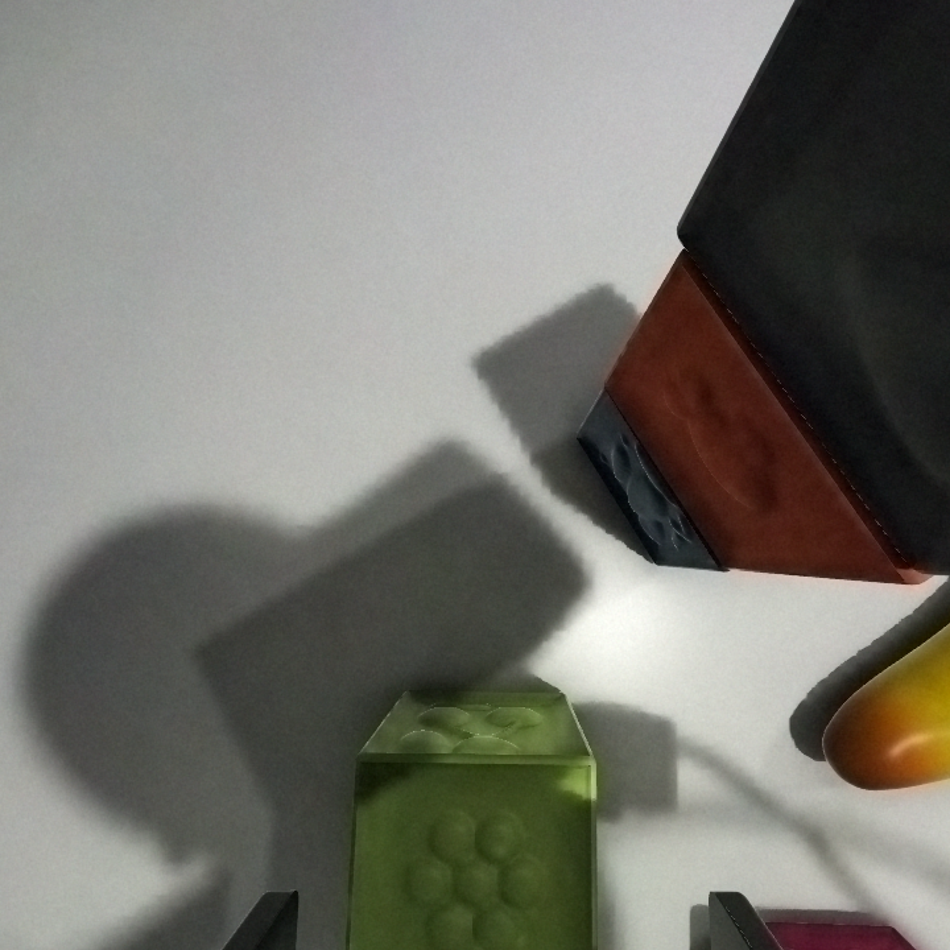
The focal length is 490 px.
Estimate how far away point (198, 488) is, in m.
0.17
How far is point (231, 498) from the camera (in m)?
0.17
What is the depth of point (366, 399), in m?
0.17
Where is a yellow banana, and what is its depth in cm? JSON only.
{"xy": [908, 735], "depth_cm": 13.5}
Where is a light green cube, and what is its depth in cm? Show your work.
Pixel: (513, 810)
Edges: (349, 860), (597, 860)
Apparent size = 597 - 349 = 248 px
Real size ≈ 5.3 cm
Depth = focal length * real size / apparent size = 490 * 5.3 / 248 = 10.5 cm
